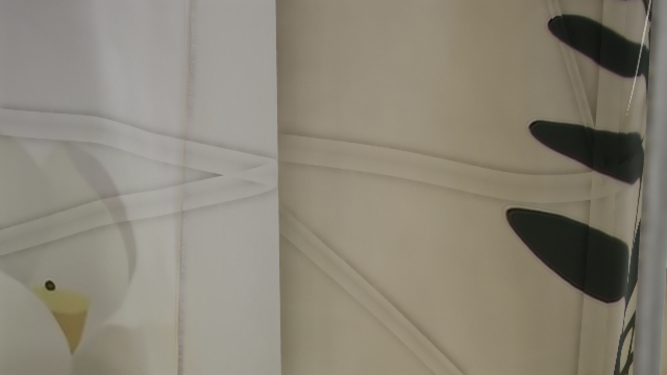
**Could you estimate how far point (181, 336) is from the camera, in m? Return JSON.**
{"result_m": 2.25}

**Tell me if point (510, 52) is beyond 0.97 metres from the camera. Return JSON.**
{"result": true}

**How much is the distance from point (510, 52) to point (541, 297), in m? Return JSON.**
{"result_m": 0.22}

**Tell me how far into the scene point (477, 311) sits, measured from the camera. I need it in m. Return JSON.**
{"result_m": 2.17}

